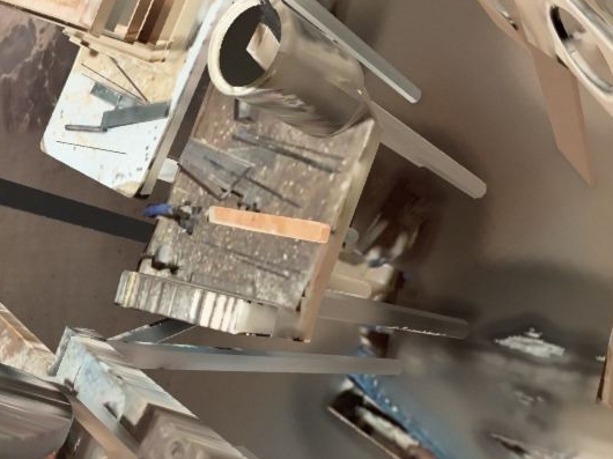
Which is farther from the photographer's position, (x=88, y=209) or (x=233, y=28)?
(x=88, y=209)

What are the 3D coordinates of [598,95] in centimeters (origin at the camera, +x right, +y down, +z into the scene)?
(32.4, -14.9, 69.4)

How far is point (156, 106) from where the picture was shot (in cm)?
86.7

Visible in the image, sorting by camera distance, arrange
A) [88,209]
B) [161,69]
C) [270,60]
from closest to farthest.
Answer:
[270,60] → [161,69] → [88,209]

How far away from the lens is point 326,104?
0.686 meters

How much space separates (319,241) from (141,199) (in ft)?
0.966

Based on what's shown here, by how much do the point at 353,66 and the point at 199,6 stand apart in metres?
0.273

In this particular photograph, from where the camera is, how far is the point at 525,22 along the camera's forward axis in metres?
0.786

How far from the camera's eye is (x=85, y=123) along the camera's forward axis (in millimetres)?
968

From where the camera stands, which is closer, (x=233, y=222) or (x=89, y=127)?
(x=233, y=222)

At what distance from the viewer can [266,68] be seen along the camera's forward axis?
62.3 centimetres

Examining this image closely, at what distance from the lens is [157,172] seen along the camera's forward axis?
87.1 centimetres

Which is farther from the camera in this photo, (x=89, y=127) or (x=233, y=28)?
(x=89, y=127)

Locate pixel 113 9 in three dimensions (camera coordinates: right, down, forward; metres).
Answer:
(-0.226, -0.258, 0.789)

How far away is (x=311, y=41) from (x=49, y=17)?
0.381 m

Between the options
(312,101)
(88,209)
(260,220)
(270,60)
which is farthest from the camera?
(88,209)

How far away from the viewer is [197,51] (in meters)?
0.852

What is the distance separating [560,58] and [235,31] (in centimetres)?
37.7

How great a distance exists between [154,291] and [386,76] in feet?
2.147

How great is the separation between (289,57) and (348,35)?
500 millimetres

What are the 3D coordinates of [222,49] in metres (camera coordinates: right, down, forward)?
(-0.087, -0.188, 0.689)

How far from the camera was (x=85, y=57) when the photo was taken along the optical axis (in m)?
1.006

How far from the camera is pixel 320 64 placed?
0.656 metres
